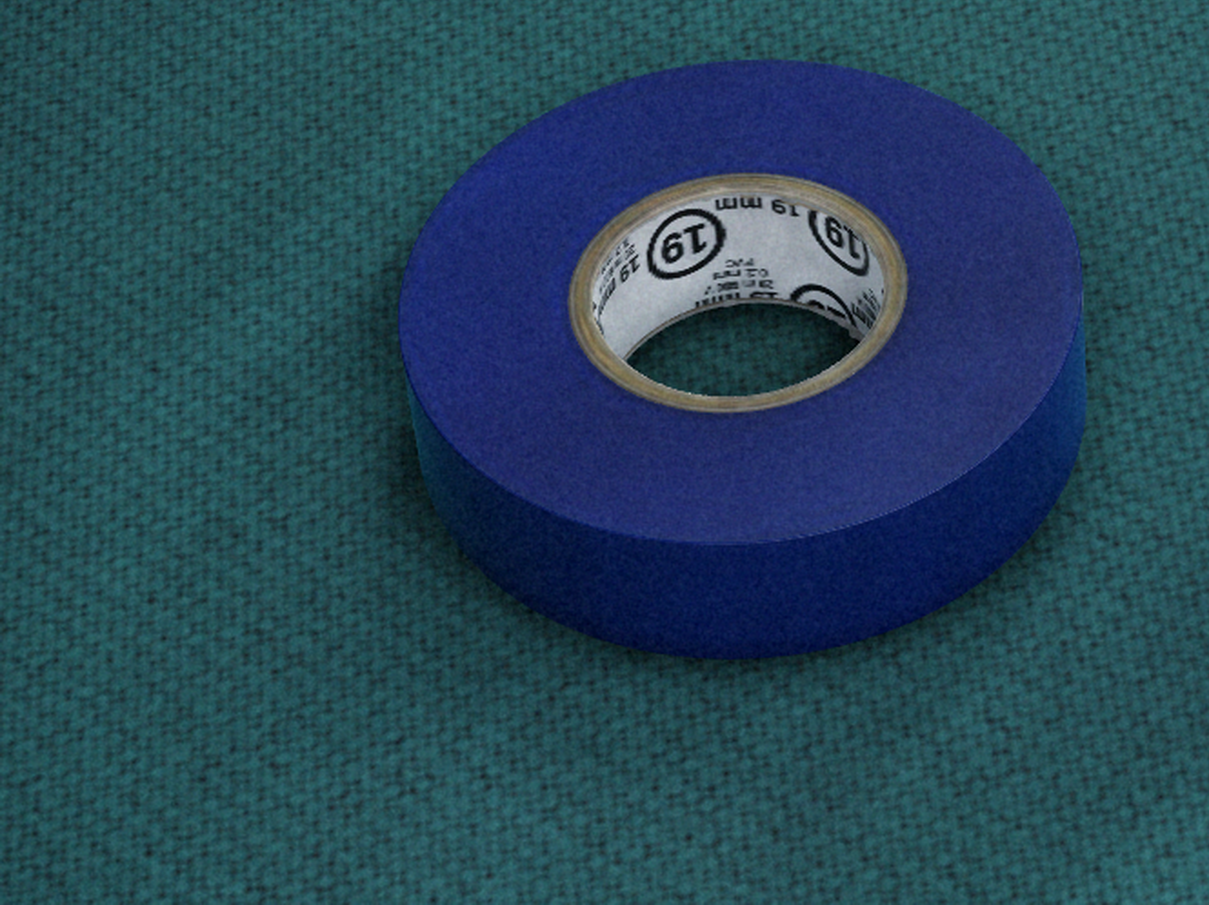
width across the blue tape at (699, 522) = 0.074 meters
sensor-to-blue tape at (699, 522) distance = 0.521 meters
